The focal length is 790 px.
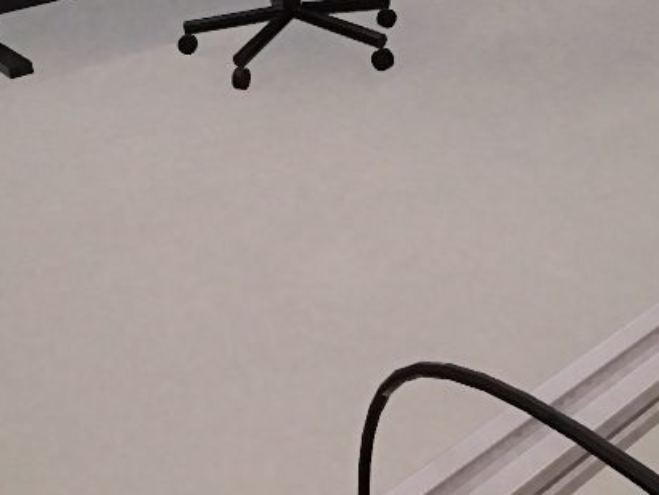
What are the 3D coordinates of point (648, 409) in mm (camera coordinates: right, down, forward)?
(92, 46, 245)

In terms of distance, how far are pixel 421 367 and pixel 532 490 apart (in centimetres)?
4.0

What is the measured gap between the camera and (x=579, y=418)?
0.725 ft

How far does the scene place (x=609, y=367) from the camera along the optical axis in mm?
244

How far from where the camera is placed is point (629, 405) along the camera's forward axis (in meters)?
0.23

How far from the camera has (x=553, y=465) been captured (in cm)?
20.9

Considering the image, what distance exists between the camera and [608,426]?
22.2 centimetres

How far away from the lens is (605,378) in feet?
0.79

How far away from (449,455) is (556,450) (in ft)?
0.09

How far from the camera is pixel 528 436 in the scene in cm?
22.4

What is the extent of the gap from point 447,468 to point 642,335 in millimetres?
82

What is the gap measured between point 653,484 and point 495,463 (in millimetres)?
65

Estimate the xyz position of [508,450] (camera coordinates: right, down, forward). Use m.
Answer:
(0.047, 0.053, 0.220)

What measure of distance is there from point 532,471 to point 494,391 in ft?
0.11

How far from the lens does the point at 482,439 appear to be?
8.47 inches

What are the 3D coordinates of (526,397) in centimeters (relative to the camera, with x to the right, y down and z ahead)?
(4.2, 3.2, 17.9)

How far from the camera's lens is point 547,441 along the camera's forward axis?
0.21 metres
